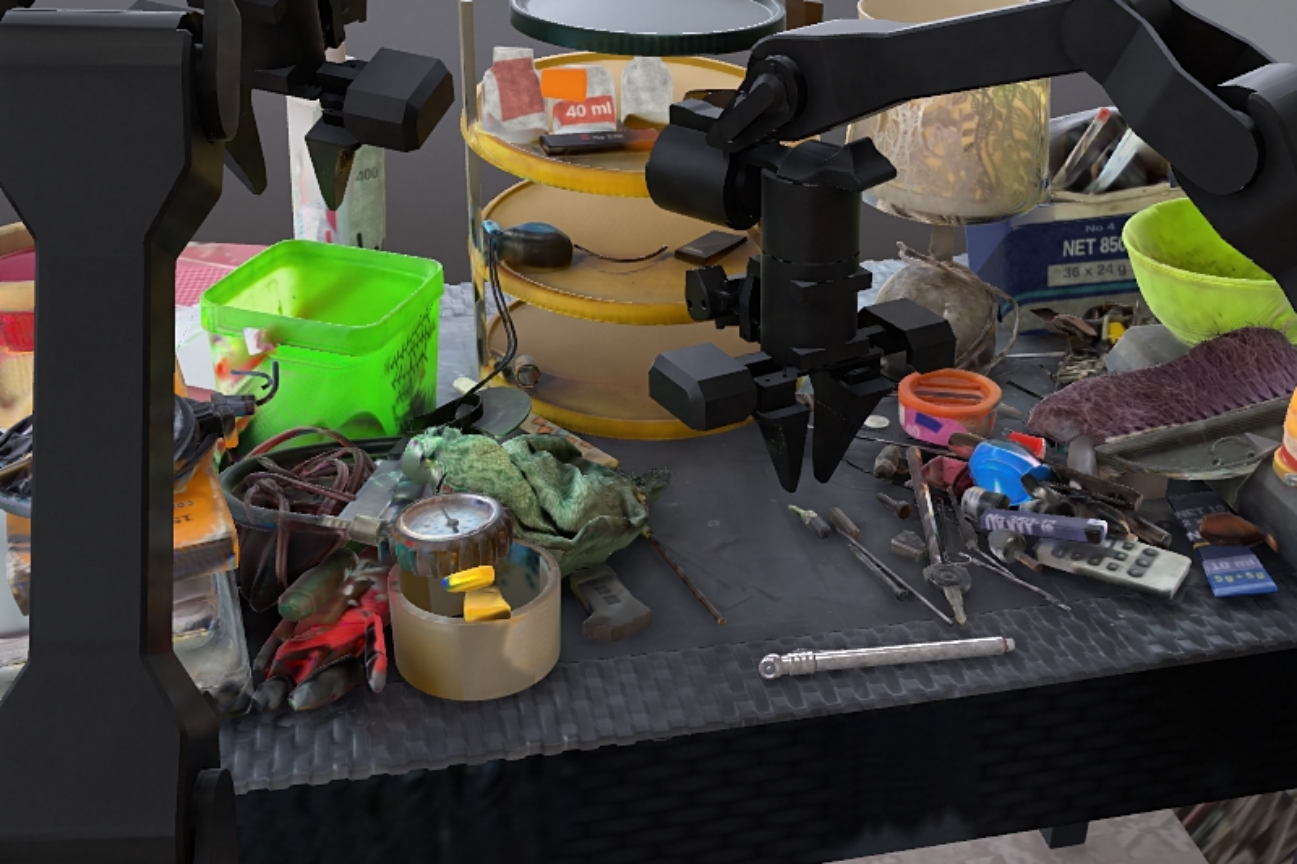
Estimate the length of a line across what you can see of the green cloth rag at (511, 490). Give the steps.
Actual size ~ 13.8 cm
Endpoints: (404, 457), (641, 531)
Size in pixels = sqrt((641 - 404)**2 + (531 - 457)**2) = 248 px
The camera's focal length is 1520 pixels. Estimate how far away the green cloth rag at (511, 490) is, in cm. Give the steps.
Distance from the camera = focal length * actual size / size in pixels = 1520 * 13.8 / 248 = 84.6 cm
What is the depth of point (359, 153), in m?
1.072
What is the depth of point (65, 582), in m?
0.523
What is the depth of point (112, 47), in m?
0.530
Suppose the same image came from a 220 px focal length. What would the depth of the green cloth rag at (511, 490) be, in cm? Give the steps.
Distance from the camera = focal length * actual size / size in pixels = 220 * 13.8 / 248 = 12.2 cm
